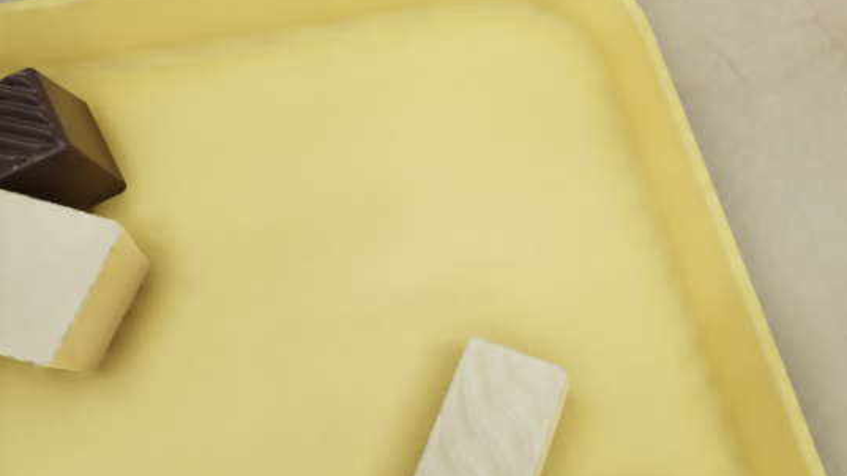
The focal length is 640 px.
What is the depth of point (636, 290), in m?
0.127
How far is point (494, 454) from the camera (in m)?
0.103
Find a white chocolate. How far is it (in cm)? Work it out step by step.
Pixel: (494, 401)
Endpoints: (430, 434), (540, 474)
Span in pixels = √((540 − 430)² + (474 − 434)²) = 117 px
Physical span ≈ 1.9 cm
Depth = focal length × physical span / span in pixels = 640 × 1.9 / 117 = 10.4 cm
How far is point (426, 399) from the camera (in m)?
0.119
